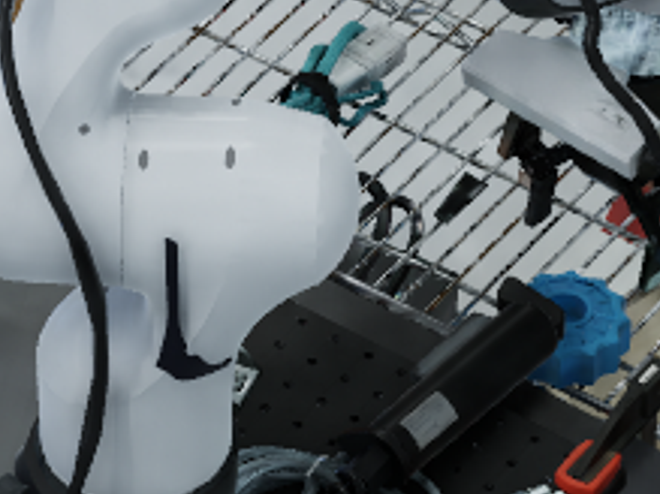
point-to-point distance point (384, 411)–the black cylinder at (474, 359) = 0.07m.
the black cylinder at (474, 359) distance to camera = 3.69m.
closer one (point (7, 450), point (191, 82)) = Point (7, 450).
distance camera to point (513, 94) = 3.66m.
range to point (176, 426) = 3.37m.
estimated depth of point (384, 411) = 3.72m.
